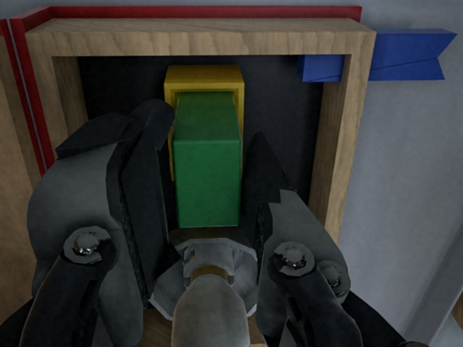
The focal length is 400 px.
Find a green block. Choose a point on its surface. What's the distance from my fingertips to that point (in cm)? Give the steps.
Where the fingertips would meet: pixel (208, 153), depth ≈ 13.4 cm
Green block: pixel (194, 156), depth ≈ 10.8 cm
Ahead = object depth - fingertip depth = 10.8 - 13.4 = -2.6 cm
Right of the fingertips ≈ -0.2 cm
Down from the fingertips ≈ 0.2 cm
Distance = √(ahead² + right² + down²) = √((-2.6)² + (-0.2)² + 0.2²) = 2.6 cm
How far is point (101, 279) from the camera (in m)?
0.077
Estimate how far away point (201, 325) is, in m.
0.143
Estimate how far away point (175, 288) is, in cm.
19.4
